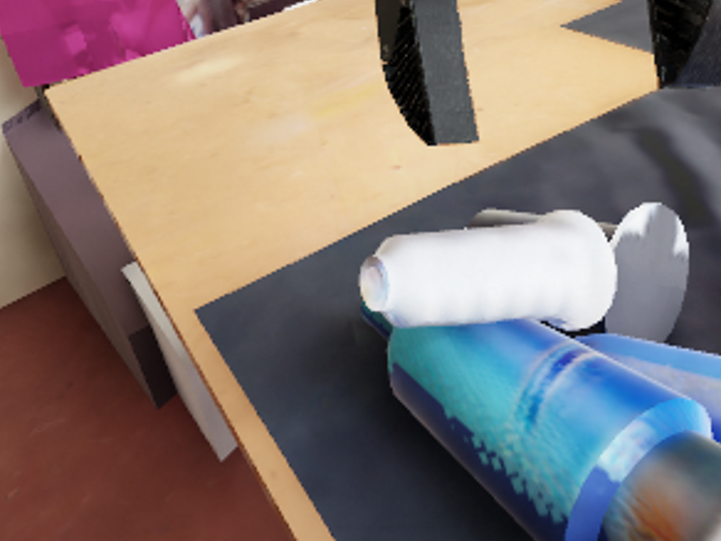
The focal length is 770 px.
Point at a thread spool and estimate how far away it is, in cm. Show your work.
Location: (569, 280)
Endpoints: (361, 270), (617, 270)
Size in pixels = 617 − 361 = 256 px
True size ≈ 12.3 cm
Distance from the camera = focal length × true size ÷ size in pixels = 770 × 12.3 ÷ 256 = 37.0 cm
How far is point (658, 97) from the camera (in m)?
0.657
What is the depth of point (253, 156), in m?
0.694
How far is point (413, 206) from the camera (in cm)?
57.4
